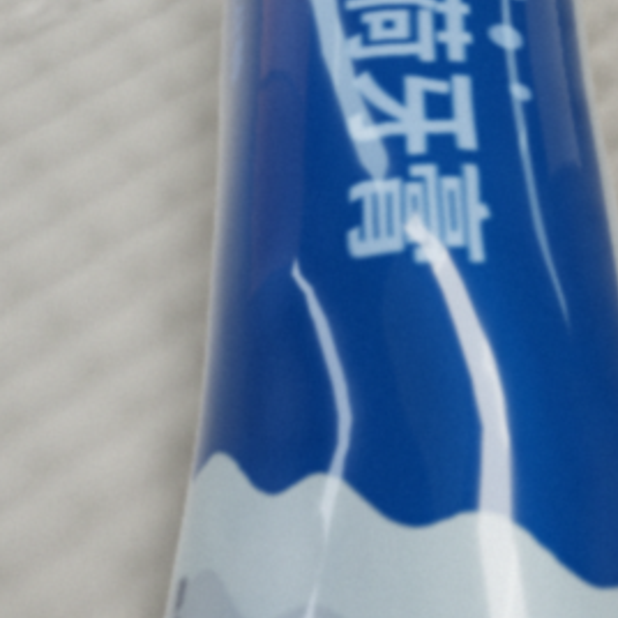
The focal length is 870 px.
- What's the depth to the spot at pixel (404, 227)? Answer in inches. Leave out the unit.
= 2.6
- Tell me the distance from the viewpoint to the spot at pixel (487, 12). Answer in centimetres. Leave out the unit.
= 7.7
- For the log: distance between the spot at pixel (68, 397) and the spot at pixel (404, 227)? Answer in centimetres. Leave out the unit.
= 5.3
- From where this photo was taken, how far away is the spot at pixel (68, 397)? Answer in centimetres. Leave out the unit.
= 10.2
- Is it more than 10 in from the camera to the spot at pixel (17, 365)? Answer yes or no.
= no
